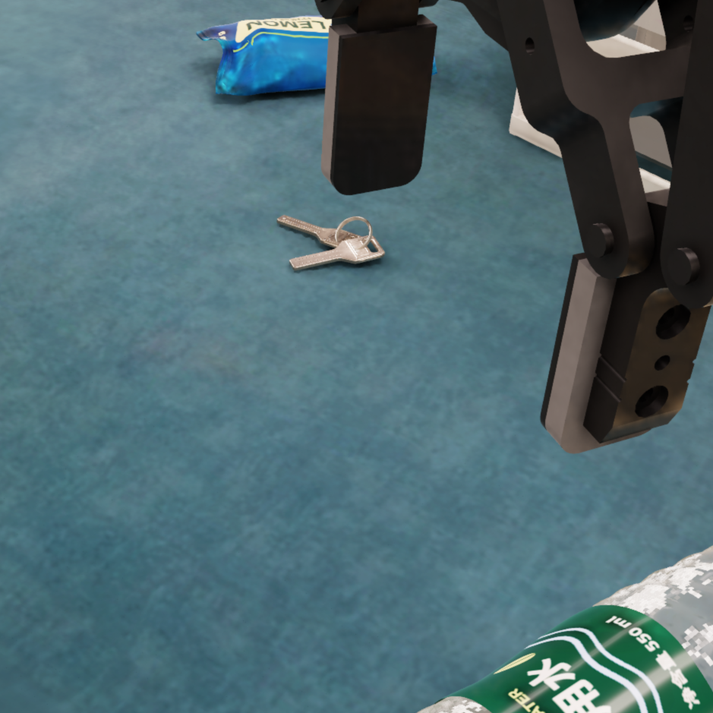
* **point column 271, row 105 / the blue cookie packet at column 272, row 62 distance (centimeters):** 2
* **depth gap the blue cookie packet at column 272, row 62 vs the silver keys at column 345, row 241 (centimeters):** 11
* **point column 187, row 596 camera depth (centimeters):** 41
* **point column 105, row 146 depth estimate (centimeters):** 64
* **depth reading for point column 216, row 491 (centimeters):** 45
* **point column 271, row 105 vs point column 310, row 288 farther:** point column 271, row 105
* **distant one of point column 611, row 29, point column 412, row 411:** point column 412, row 411
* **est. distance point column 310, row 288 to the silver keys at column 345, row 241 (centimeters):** 4
